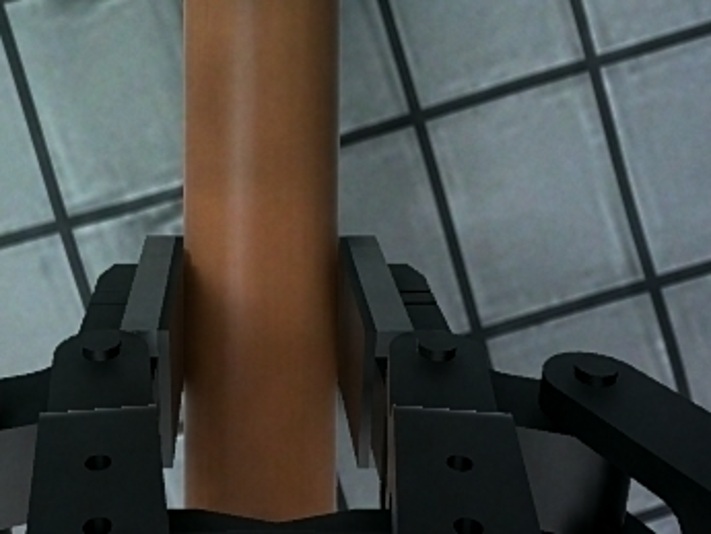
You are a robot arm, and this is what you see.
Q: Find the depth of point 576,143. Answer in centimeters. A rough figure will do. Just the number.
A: 20
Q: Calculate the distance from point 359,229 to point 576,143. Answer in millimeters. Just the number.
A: 48
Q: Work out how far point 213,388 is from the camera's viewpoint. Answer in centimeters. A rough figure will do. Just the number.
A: 14
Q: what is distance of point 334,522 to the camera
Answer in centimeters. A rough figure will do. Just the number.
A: 9
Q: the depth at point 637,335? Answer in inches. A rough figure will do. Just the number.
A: 8
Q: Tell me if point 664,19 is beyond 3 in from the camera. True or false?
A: True.
